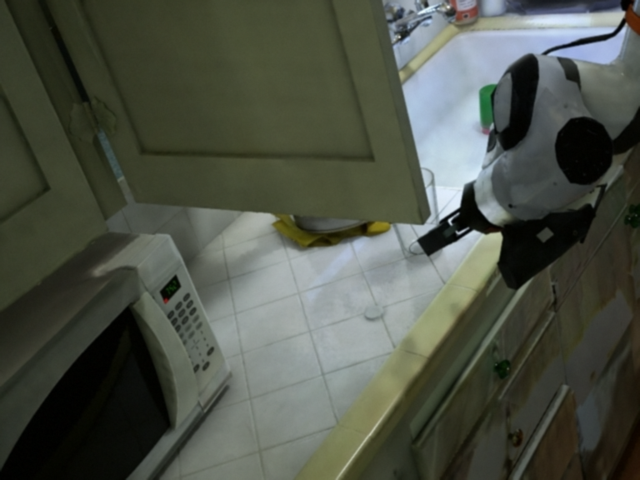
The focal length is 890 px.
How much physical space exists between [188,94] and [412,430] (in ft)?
1.915

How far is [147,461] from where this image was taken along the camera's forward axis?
1.143m

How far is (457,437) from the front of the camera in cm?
132.2

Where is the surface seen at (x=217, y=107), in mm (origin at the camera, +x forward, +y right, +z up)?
(933, -107, 138)

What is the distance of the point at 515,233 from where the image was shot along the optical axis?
42.28 inches

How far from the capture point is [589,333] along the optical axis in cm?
176.3

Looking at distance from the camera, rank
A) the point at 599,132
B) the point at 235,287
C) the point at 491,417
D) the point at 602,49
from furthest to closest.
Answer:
the point at 602,49 → the point at 235,287 → the point at 491,417 → the point at 599,132

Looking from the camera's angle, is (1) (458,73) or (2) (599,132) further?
(1) (458,73)

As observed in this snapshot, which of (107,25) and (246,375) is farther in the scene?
(246,375)

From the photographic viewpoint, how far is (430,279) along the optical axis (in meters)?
1.385

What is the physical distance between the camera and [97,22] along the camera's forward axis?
946 mm

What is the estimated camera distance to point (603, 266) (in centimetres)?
177.6

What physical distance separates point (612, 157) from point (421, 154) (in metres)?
1.169

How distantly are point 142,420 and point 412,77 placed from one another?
1.244 meters

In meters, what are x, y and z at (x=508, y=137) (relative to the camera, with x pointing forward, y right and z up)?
(0.986, 0.209, 0.113)

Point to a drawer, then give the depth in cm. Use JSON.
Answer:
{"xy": [447, 428], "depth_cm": 129.3}

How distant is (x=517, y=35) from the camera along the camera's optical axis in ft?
7.130

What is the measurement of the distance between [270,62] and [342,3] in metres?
0.117
